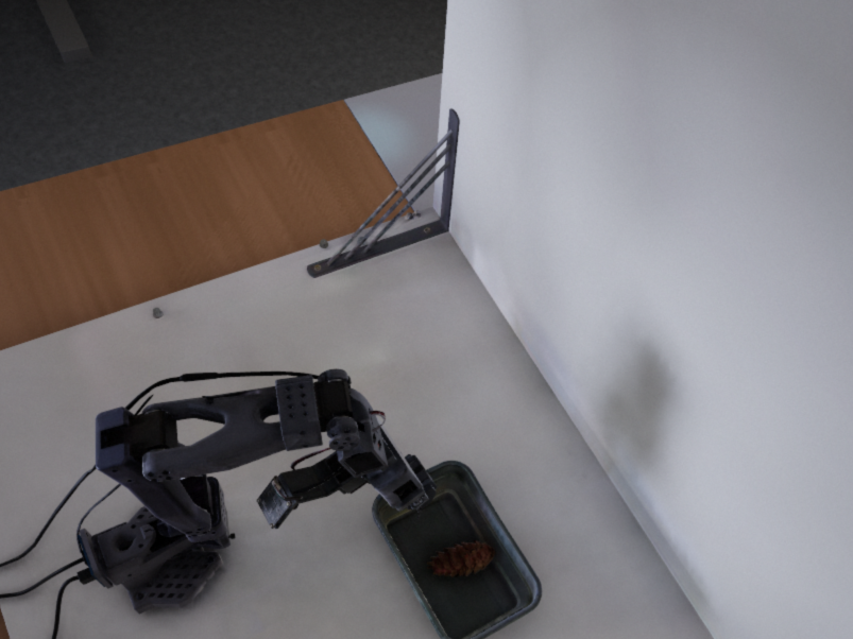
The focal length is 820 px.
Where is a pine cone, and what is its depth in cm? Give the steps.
Pixel: (446, 563)
Edge pixels: (427, 562), (493, 555)
Size in pixels = √((493 − 427)² + (562 − 555)²) = 66 px
Real size ≈ 6.7 cm
Depth = focal length × real size / size in pixels = 820 × 6.7 / 66 = 83.2 cm
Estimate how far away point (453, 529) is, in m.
0.855
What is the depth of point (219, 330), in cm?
94.6
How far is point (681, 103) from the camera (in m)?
0.574
